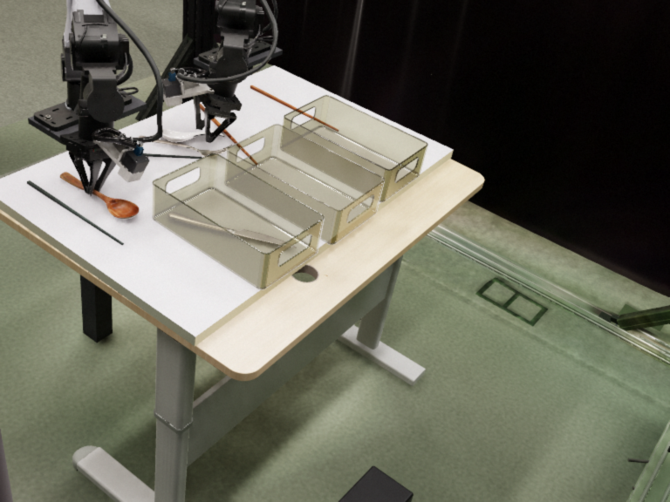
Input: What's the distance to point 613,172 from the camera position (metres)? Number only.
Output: 2.39
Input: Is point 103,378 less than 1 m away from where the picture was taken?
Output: no
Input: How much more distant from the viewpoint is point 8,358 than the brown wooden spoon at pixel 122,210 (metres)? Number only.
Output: 0.52
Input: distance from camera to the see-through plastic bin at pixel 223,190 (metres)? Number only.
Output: 1.39
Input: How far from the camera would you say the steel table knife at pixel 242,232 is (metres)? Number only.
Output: 1.31
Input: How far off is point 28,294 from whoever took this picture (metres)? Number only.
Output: 2.02
